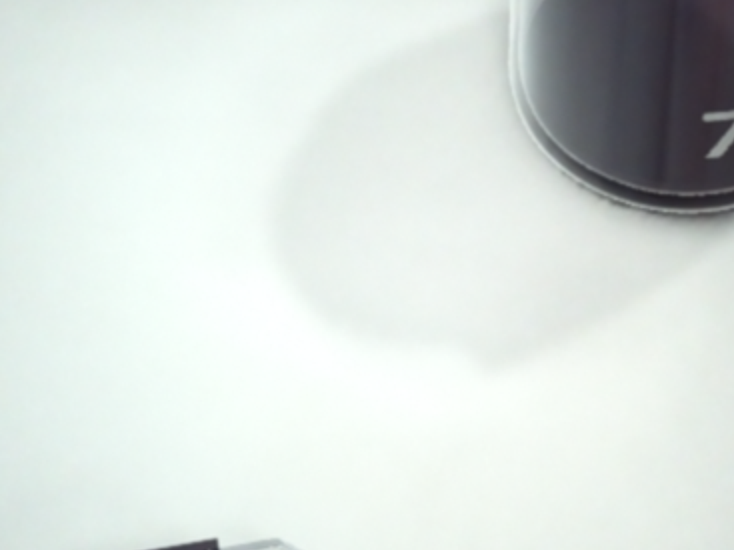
Tell me how far into the scene pixel (651, 271) sits, measured from the camera. Roughly is fine.
Answer:
0.73 meters
I need to know: is pixel (23, 469) over 0.3 meters from the camera?
Answer:
Yes
distance from camera to pixel (357, 527)? Roughly is fine.
Answer:
0.70 meters
What depth would a depth sensor at the camera report for pixel (555, 259)? Roughly is fine.
Answer:
0.74 meters
Looking at this photo, what's the depth of pixel (369, 233)? Roughly is fine.
Answer:
0.74 meters
is pixel (439, 449) further away than 0.29 meters from cam
Answer:
Yes
